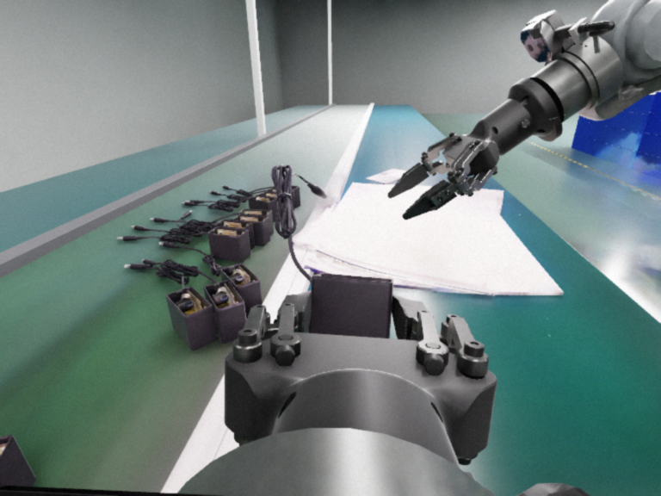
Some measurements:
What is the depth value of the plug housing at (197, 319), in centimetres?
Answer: 32.8 centimetres
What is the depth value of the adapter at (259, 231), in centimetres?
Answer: 53.9 centimetres
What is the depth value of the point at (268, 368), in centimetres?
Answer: 12.0 centimetres
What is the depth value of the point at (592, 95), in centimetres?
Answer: 37.4 centimetres
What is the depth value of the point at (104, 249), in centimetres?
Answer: 55.2 centimetres
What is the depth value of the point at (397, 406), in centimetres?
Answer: 8.3 centimetres
